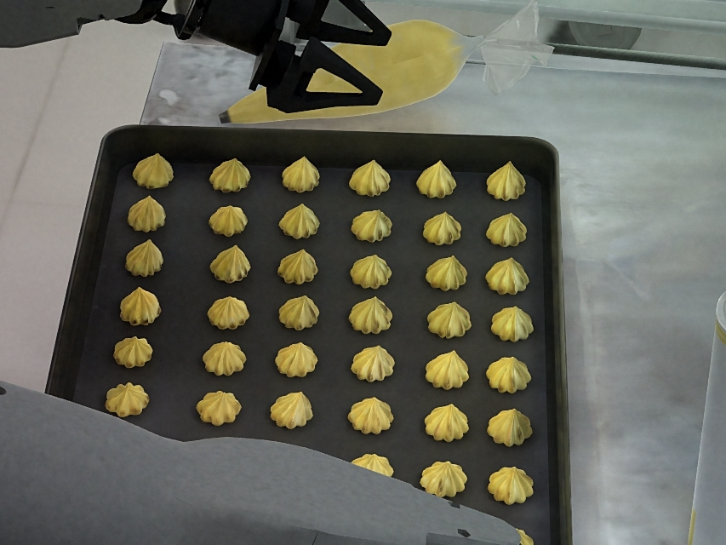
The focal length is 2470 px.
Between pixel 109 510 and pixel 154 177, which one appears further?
pixel 154 177

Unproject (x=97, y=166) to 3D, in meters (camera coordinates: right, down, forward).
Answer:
(-0.228, -0.091, 2.120)

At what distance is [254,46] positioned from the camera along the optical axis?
2007mm

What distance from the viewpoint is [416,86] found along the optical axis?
2.220m

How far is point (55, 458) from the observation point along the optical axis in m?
1.196

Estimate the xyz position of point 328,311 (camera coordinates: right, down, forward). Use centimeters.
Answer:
(-2.8, 3.2, 201.8)

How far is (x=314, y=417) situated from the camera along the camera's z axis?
191.6 cm

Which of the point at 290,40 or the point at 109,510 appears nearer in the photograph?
the point at 109,510

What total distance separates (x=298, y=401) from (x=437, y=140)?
358mm

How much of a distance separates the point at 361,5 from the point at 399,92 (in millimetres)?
173

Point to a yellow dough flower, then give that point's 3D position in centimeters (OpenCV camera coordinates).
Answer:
(299,178), at (-5.5, -8.1, 213.8)

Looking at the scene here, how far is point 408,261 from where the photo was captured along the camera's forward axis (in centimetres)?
207.0

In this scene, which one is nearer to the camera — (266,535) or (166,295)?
(266,535)

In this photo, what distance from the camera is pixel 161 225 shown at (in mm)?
2101

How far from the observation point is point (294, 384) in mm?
1946

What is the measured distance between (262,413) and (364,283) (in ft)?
0.566

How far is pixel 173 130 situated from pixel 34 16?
0.220 meters

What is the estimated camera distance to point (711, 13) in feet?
7.542
